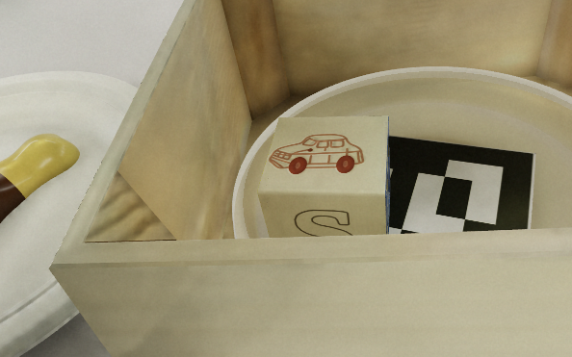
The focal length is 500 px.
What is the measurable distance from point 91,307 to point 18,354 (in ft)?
0.181

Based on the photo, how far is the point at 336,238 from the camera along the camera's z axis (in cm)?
7.0

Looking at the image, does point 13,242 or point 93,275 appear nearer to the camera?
point 93,275

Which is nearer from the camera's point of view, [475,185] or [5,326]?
[5,326]

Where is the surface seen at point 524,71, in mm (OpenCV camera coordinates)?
(89, -40, 188)

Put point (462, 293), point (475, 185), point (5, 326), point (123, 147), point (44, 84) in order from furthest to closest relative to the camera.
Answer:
point (44, 84) → point (475, 185) → point (5, 326) → point (123, 147) → point (462, 293)

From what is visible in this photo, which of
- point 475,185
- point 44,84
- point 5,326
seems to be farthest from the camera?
point 44,84

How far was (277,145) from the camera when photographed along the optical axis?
0.427 ft

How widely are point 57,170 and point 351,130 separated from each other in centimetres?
11.7

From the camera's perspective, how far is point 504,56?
18.4 cm

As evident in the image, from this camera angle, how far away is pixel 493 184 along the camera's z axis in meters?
0.149

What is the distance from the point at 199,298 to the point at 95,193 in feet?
0.085

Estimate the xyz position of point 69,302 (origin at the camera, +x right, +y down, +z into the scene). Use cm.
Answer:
(-5.4, 3.1, 12.6)

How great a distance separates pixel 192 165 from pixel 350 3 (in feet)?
0.287

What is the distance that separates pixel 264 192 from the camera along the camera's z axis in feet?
0.390

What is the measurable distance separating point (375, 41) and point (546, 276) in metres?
0.134

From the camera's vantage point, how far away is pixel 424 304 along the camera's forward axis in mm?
73

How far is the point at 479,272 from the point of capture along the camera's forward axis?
2.63 inches

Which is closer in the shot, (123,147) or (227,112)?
(123,147)

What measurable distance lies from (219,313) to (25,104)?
0.572ft

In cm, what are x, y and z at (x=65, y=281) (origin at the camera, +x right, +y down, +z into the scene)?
(-3.4, 1.6, 7.6)

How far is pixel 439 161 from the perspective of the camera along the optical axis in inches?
6.26

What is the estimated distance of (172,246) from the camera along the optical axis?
2.88 inches
